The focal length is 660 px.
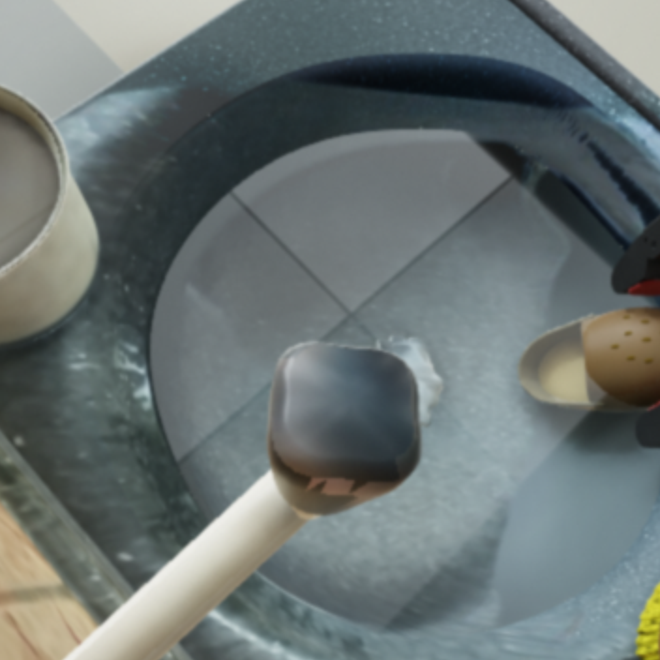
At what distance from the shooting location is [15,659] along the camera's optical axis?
205mm

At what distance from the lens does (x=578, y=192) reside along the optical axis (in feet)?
1.944

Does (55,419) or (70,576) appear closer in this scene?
(70,576)

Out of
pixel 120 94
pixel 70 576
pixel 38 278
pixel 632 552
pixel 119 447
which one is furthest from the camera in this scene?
pixel 120 94

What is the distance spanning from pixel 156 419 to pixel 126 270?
0.364 feet

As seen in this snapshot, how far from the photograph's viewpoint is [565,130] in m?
0.582

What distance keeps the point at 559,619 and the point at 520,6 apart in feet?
1.651

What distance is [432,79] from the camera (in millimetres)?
575

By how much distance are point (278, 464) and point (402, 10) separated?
0.559 metres

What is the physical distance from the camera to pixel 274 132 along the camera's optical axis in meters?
0.563

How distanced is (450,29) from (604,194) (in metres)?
0.192

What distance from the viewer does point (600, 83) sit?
576 mm

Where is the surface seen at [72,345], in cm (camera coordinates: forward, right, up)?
(44.9, -17.6, -1.2)

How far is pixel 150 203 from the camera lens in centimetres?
50.1

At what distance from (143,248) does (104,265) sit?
40 millimetres

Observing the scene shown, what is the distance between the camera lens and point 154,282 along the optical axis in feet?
1.697

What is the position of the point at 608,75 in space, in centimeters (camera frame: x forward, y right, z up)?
(57.1, 23.3, 21.1)

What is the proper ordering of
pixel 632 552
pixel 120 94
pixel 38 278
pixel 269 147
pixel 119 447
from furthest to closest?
1. pixel 269 147
2. pixel 120 94
3. pixel 632 552
4. pixel 119 447
5. pixel 38 278

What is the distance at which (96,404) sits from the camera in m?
0.437

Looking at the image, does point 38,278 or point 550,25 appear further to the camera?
point 550,25

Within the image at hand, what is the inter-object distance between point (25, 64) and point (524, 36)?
129.3 cm

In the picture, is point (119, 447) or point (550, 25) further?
point (550, 25)

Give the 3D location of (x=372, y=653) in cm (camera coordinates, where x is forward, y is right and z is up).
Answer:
(42.3, 2.8, -21.5)
